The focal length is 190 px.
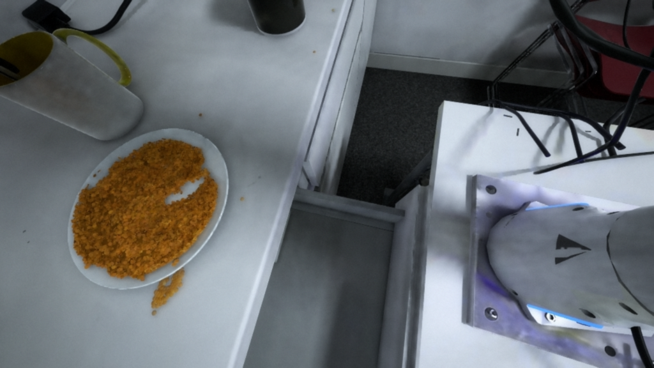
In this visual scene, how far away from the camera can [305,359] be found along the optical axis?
338 millimetres

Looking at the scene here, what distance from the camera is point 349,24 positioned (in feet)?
1.384

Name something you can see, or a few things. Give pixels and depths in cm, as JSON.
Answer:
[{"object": "plate", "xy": [193, 173], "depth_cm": 24.1}]

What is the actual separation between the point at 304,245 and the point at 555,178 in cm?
49.5

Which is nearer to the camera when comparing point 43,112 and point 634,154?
point 43,112

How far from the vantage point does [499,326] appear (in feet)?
0.929

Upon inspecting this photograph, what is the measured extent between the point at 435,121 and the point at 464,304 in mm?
1242

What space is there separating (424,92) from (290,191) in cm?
147.9

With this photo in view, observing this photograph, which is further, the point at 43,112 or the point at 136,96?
the point at 136,96

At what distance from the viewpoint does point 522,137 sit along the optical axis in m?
0.383

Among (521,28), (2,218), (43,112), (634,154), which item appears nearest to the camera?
(43,112)

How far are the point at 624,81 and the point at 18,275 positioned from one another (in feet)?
5.215

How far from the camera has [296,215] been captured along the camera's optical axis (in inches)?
16.58

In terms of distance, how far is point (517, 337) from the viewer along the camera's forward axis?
0.910ft

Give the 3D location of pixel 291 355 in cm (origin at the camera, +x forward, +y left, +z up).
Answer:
(34.1, 6.4, -30.9)

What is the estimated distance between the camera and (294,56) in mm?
302

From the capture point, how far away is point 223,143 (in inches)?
10.23

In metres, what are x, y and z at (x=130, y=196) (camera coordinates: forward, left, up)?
(0.233, 0.242, -0.015)
